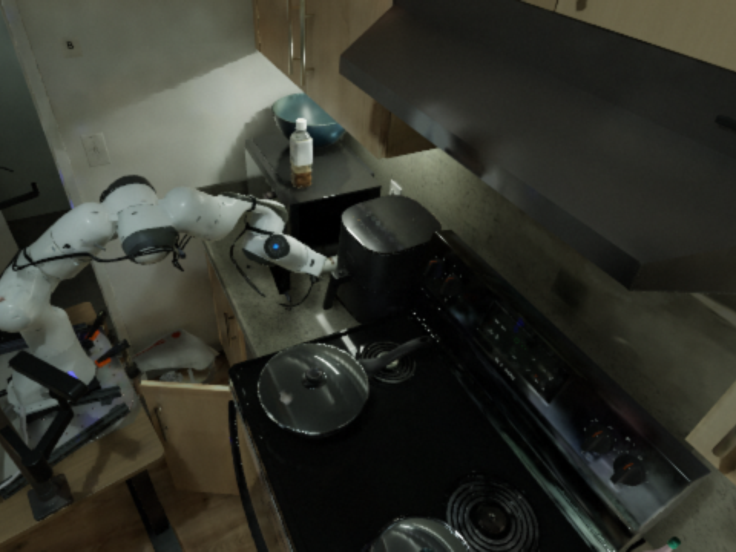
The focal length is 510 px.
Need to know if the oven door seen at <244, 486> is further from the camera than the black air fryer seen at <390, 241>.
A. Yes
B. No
B

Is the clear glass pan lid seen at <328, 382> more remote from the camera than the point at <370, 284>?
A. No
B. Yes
A

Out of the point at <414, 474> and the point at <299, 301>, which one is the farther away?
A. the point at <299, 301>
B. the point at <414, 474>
A

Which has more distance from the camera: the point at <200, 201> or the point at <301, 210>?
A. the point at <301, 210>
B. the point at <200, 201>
A

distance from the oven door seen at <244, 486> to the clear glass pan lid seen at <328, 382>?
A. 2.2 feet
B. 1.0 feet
B

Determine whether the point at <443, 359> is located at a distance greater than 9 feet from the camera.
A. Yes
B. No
B

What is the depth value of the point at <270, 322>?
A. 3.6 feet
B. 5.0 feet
B

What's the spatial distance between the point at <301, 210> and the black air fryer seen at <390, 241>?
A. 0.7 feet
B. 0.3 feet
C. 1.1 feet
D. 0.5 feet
C

